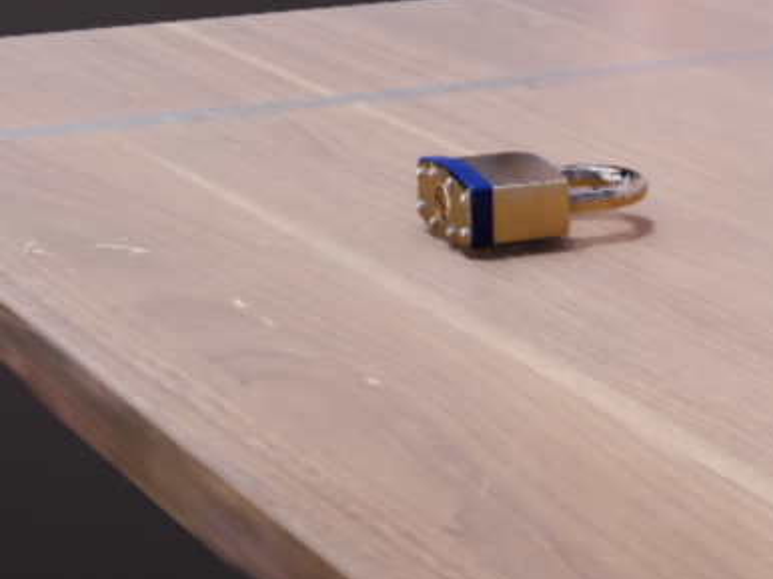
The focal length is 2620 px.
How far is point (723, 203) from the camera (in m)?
0.95
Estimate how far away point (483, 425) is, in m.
0.70
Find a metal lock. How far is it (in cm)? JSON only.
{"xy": [503, 201], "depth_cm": 87.1}
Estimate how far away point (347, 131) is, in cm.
106.3
